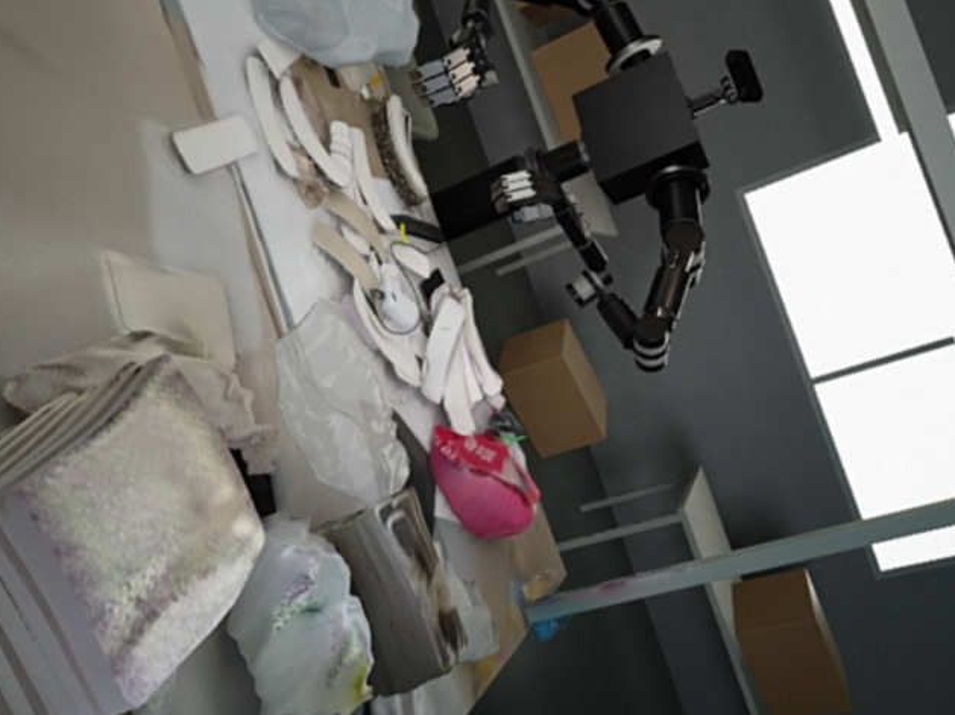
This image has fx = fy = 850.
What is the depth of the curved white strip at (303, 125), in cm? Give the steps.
Physical size: about 23.1 cm
Opposite edges: (278, 85), (342, 186)
Size in the image = sqrt((342 - 278)^2 + (186 - 85)^2) = 120 px
Depth = focal length * physical size / size in the image = 850 * 23.1 / 120 = 163.6 cm
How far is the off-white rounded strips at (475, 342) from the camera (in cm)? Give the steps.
Physical size: about 24.7 cm
Opposite edges: (460, 296), (493, 396)
Size in the image = sqrt((493 - 460)^2 + (396 - 296)^2) = 105 px
Depth = focal length * physical size / size in the image = 850 * 24.7 / 105 = 200.0 cm
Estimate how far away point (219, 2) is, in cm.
162.5
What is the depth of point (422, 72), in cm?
193.8
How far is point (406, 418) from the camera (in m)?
1.758
